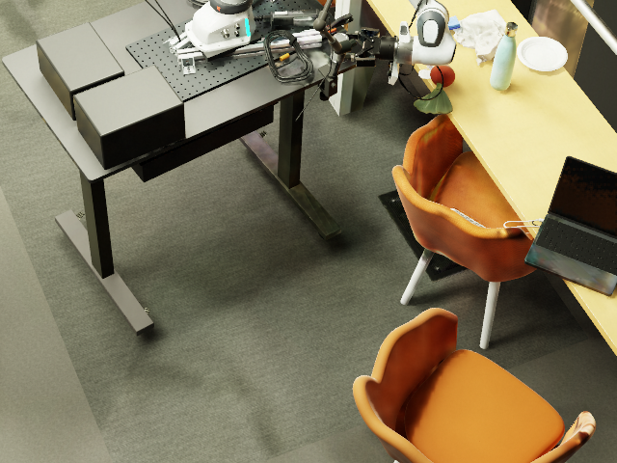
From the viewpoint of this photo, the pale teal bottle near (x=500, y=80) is 14.5 ft away.
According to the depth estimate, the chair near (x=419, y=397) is 13.3 ft from the camera.
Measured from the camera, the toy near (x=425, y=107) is 14.4 ft away.
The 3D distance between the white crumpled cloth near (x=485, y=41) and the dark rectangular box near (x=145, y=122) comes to 4.2 ft.
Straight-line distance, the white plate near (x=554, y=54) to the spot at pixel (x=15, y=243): 6.7 ft.
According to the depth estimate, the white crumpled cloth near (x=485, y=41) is 14.8 ft from the camera.
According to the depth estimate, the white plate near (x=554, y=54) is 15.0 ft from the camera.
